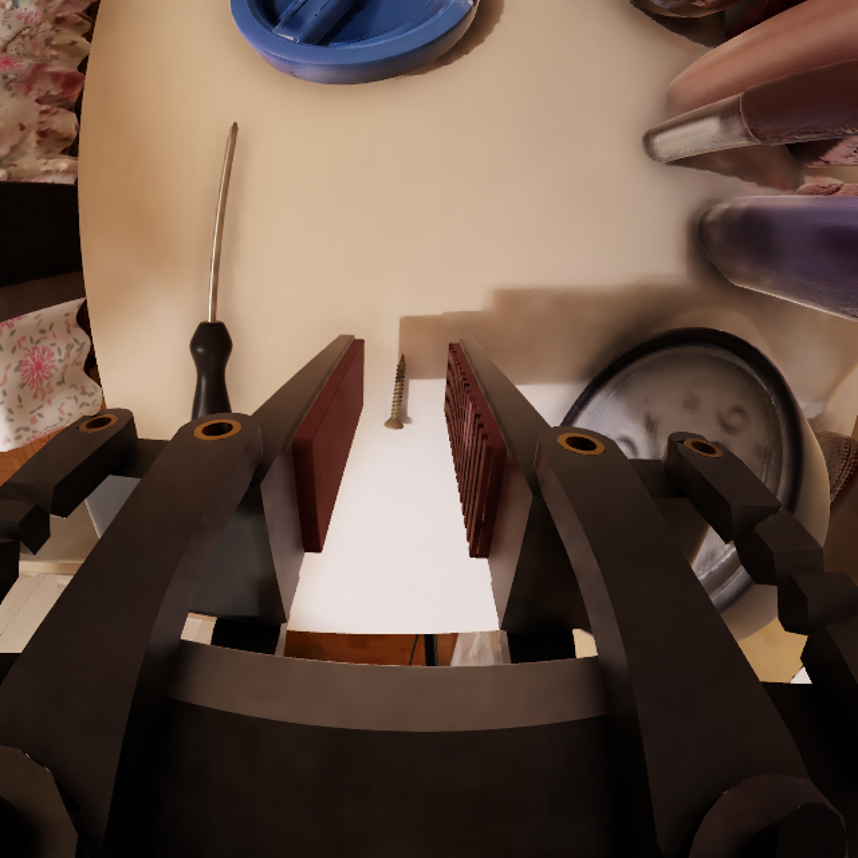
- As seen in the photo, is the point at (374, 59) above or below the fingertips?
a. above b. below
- a
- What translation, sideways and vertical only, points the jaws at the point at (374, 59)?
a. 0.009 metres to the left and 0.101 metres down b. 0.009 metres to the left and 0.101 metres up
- b
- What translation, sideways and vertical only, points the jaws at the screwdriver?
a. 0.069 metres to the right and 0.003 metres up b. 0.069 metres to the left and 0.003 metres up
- b
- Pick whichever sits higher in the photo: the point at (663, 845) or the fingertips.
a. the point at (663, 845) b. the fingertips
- b
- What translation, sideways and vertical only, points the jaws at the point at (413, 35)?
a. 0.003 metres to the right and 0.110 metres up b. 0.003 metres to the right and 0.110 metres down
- a
